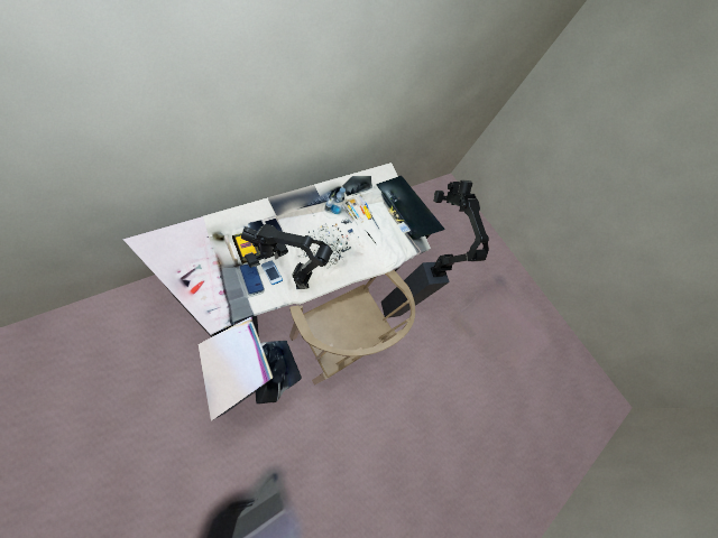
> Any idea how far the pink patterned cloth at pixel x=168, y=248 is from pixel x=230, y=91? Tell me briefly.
Looks like 0.75 m.
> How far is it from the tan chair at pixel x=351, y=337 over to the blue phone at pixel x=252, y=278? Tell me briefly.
They're about 0.68 m apart.
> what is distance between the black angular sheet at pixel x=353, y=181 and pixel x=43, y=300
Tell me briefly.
Close to 1.91 m.
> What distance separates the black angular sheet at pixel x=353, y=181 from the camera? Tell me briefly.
Approximately 1.84 m.
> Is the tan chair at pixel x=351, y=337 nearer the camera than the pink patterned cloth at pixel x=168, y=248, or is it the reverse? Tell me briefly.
Should be the pink patterned cloth.
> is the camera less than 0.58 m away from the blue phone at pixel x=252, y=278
no
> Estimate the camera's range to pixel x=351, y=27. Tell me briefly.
I'd estimate 1.24 m.
